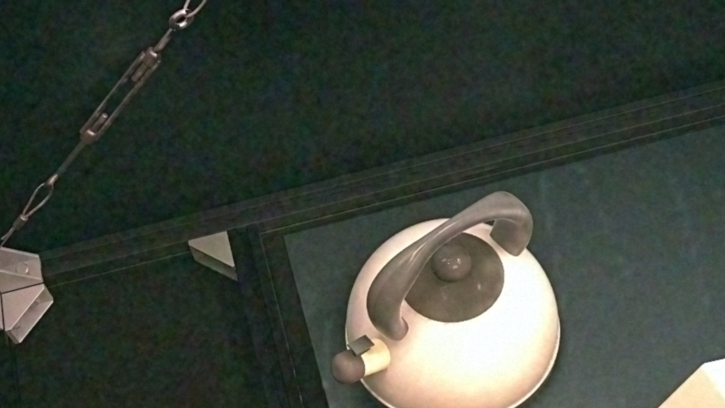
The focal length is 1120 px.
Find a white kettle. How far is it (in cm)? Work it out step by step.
Position in the image: (385, 335)
Edge pixels: (332, 374), (550, 285)
Apparent size = √((550 - 332)² + (374 - 285)²) = 235 px
True size ≈ 13.5 cm
Depth = focal length · true size / apparent size = 1120 · 13.5 / 235 = 64.3 cm
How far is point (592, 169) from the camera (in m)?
0.724
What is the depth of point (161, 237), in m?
0.711
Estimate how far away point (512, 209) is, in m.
0.588
